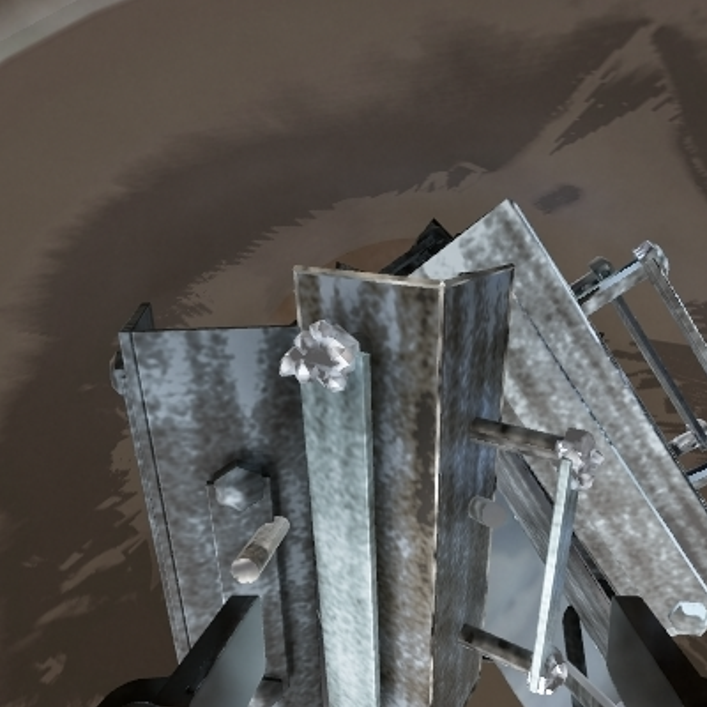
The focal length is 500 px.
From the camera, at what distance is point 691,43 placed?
84 millimetres

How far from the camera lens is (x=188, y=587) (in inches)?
6.32

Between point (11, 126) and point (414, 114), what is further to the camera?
point (414, 114)

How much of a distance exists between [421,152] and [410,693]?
0.585 feet

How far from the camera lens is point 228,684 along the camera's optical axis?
100mm

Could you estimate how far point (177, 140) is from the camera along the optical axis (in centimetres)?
11.6

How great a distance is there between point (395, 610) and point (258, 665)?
0.053 meters

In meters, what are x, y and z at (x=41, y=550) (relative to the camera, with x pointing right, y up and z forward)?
(-0.102, -0.069, 0.182)

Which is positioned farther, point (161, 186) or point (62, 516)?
point (62, 516)

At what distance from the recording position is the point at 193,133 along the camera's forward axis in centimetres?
11.6

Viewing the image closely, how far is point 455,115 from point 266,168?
5.2cm

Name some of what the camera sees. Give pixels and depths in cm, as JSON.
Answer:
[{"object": "metal bracket", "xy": [557, 384], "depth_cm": 15.5}]

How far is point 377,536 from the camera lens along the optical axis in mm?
150

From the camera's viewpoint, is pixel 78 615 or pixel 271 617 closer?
pixel 271 617

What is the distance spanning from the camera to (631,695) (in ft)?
0.300

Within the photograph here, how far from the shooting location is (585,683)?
15.7 centimetres

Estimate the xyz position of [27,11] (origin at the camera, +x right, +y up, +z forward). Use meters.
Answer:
(-0.037, 0.040, 0.075)

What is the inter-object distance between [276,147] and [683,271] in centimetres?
14.5
